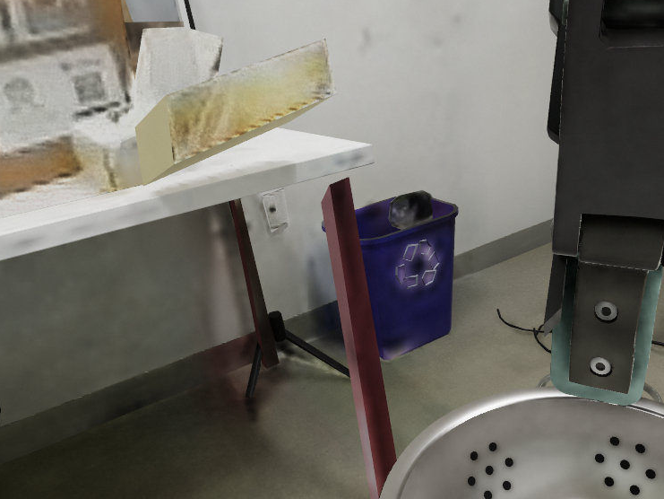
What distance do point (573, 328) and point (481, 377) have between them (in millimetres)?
1377

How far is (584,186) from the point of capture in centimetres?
9.2

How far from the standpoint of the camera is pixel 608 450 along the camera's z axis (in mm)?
158

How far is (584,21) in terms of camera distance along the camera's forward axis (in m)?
0.08

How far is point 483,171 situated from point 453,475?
187.7 cm

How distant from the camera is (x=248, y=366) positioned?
1668mm

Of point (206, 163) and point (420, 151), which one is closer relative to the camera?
point (206, 163)

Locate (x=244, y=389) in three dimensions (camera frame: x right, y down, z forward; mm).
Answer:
(-243, 391, 1557)

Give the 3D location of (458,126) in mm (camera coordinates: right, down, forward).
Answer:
(432, -420, 1830)

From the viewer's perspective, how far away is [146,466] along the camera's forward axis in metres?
1.33

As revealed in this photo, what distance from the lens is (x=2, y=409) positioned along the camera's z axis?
1420 mm

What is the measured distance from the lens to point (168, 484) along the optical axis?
1261 millimetres

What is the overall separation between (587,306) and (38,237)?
2.017ft

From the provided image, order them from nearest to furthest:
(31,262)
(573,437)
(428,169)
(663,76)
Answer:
(663,76), (573,437), (31,262), (428,169)

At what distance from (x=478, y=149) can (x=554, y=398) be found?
1835mm

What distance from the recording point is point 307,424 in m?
1.37

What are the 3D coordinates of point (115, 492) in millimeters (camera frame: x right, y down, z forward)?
(-481, 541, 1269)

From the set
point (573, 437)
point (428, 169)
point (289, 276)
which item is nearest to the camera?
point (573, 437)

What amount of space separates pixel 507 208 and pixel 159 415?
137.9 cm

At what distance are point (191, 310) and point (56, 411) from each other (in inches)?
16.10

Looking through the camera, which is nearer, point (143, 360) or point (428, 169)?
point (143, 360)

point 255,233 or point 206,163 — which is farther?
point 255,233

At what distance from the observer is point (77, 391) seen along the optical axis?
1.49 meters
